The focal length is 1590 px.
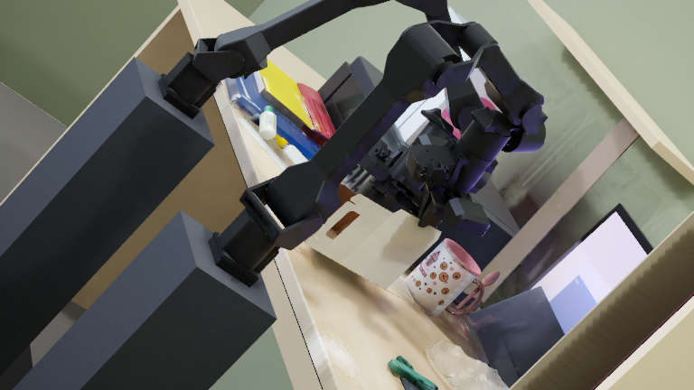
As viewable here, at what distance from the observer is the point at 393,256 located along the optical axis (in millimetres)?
2363

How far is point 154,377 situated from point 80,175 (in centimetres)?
48.4

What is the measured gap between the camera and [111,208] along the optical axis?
247.6cm

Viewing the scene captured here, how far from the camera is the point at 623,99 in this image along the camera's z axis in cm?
272.5

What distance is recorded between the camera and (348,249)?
2.329 metres

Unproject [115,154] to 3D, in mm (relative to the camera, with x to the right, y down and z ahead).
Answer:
(-354, -61, 2430)

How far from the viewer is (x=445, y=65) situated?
1.973 m

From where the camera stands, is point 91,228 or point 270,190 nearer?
point 270,190

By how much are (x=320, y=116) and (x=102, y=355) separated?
941 mm

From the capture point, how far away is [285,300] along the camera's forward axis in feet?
10.634

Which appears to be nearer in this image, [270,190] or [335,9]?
[270,190]

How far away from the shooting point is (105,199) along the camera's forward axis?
2464 mm

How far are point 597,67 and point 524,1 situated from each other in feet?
1.826

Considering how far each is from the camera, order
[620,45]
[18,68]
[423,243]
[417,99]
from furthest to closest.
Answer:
1. [18,68]
2. [620,45]
3. [423,243]
4. [417,99]

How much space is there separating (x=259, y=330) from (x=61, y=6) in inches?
91.73

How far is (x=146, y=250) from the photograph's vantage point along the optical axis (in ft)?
6.942

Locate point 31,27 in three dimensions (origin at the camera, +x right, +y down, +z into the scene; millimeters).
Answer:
(-835, -443, 4210)

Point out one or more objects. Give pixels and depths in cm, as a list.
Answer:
- white bottle (268,118): 269.0 cm
- ruler (247,127): 266.6 cm
- yellow notebook (270,76): 288.6 cm
